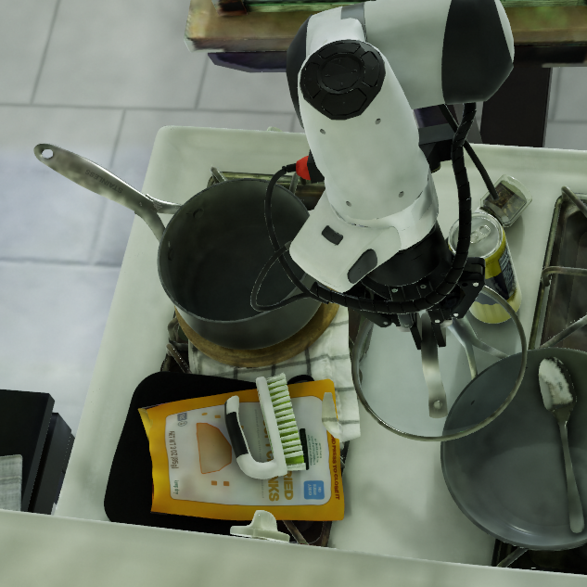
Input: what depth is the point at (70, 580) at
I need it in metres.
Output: 1.70
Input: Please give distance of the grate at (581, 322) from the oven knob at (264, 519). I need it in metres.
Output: 0.42
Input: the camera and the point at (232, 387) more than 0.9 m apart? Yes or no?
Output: yes
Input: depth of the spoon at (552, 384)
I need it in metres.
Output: 1.92
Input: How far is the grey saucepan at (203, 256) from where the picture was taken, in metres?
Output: 2.08
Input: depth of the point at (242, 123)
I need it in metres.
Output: 3.32
